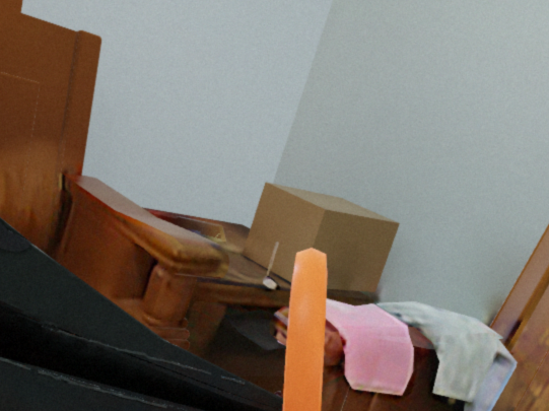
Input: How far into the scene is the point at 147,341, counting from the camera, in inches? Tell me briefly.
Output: The point at 147,341 sits 6.0 in from the camera.
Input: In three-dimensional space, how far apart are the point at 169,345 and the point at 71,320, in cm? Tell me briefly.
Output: The distance separating the point at 169,345 and the point at 71,320 is roughly 2.1 cm.
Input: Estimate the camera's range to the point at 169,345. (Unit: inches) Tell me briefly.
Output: The camera is separated from the point at 169,345 by 6.1 in.
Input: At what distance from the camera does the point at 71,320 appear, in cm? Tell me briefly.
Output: In camera coordinates, the point at 71,320 has a depth of 14.5 cm.
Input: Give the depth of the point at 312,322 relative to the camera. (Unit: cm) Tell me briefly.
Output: The distance from the camera to the point at 312,322 is 11.8 cm.
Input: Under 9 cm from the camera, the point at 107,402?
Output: No.
